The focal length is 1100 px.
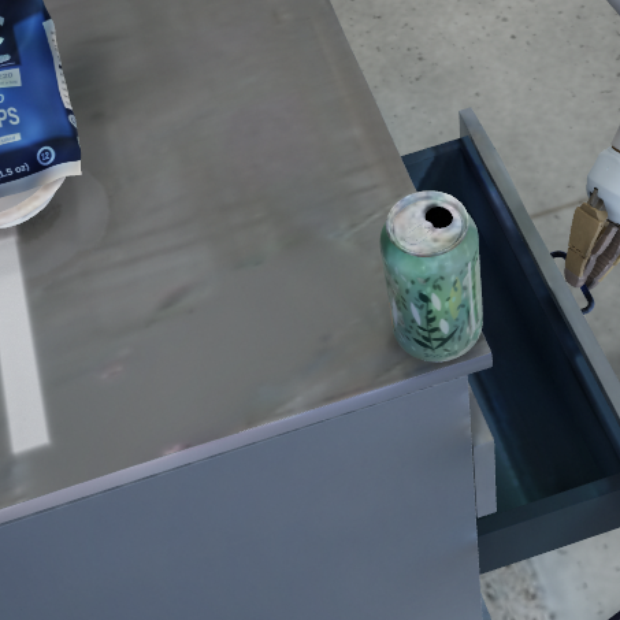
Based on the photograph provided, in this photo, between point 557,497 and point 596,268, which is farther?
point 596,268

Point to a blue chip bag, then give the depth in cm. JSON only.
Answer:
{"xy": [14, 56], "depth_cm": 90.8}

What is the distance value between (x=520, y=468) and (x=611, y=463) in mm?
115

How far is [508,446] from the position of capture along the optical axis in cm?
129.2

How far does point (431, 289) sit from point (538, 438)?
2.049 ft

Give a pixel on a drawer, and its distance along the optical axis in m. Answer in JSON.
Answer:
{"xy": [486, 466], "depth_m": 0.932}

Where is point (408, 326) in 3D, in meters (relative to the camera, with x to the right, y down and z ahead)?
(0.069, 0.011, 0.766)

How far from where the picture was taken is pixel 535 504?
3.756 ft

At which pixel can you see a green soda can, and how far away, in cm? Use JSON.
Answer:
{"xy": [441, 316], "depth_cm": 74.5}

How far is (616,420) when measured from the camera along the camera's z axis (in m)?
1.188

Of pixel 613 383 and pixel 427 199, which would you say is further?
pixel 613 383

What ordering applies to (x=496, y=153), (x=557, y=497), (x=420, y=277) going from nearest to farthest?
(x=420, y=277) < (x=557, y=497) < (x=496, y=153)

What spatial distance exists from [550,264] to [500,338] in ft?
0.412

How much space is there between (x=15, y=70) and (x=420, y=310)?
1.317 ft

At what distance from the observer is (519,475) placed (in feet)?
4.159

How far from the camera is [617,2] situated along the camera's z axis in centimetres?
125.3

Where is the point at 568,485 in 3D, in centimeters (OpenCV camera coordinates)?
(29.9, 20.2, 125.1)

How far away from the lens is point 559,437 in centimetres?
128.9

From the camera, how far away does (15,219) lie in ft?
2.912

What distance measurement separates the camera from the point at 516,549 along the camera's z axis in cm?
119.0
